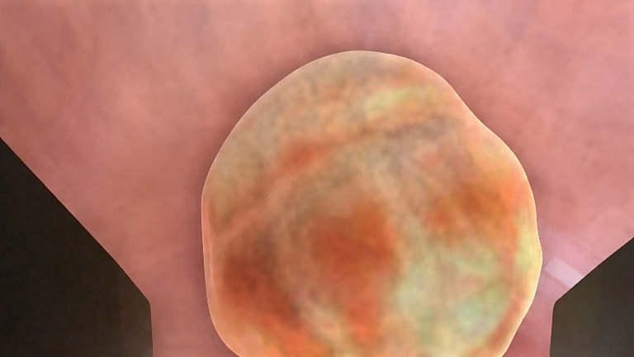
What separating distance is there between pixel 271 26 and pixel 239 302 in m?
0.064

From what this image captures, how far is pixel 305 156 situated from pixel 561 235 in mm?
86

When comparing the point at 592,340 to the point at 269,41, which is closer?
the point at 592,340

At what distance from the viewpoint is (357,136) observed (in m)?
0.098

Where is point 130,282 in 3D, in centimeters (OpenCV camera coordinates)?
(-3.1, 1.7, 8.3)

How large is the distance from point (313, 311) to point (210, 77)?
6.2 cm

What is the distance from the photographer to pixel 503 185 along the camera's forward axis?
0.100 metres

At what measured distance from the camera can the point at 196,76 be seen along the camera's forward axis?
0.119 m

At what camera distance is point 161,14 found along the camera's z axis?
0.343 ft

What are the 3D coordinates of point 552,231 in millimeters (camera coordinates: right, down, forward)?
(67, 15, 143)

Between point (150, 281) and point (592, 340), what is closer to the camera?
point (592, 340)

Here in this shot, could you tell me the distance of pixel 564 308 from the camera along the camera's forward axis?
0.292 feet

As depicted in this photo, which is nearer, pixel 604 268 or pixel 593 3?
pixel 604 268

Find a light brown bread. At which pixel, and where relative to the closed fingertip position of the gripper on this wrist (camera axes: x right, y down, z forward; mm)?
(300, 191), offset (-9, -26, -1)

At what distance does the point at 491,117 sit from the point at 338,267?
72 mm

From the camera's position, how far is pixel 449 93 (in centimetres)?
10.3

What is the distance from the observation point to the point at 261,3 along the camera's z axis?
0.114m

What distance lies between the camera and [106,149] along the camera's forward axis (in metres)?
0.115
